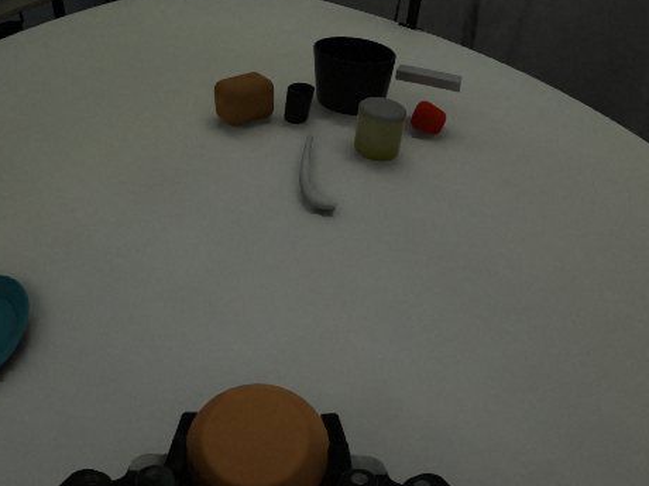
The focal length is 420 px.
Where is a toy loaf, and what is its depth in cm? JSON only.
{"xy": [232, 93], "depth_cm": 40.6}
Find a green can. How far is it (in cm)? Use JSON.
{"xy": [383, 134], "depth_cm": 37.1}
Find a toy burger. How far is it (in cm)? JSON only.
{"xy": [273, 437], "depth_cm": 12.1}
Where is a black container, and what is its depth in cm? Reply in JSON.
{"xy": [339, 66], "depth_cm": 41.7}
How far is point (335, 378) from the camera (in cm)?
23.9
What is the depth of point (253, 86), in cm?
41.4
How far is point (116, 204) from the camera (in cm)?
35.1
